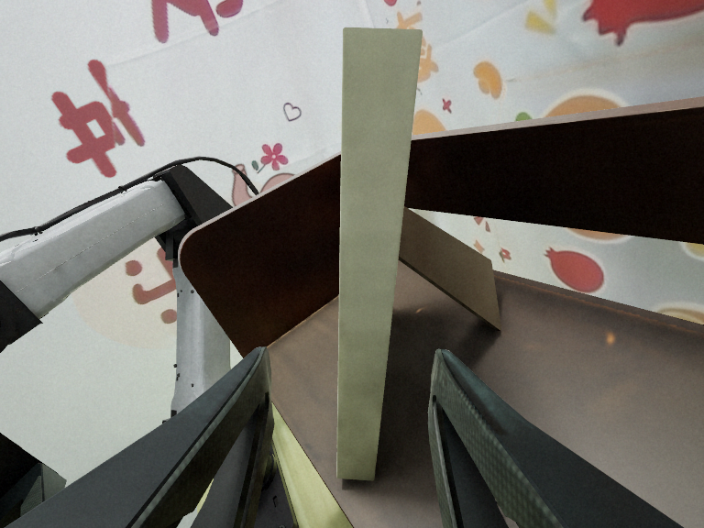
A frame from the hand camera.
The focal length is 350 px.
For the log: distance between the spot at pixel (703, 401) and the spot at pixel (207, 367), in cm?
42.0 centimetres.
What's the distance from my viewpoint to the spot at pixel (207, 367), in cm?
41.2 centimetres.
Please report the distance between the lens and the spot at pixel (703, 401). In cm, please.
15.7 centimetres.
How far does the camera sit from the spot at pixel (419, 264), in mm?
183 millimetres.
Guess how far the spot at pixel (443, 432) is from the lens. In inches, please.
3.5 inches.
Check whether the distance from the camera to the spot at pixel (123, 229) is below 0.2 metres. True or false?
False.
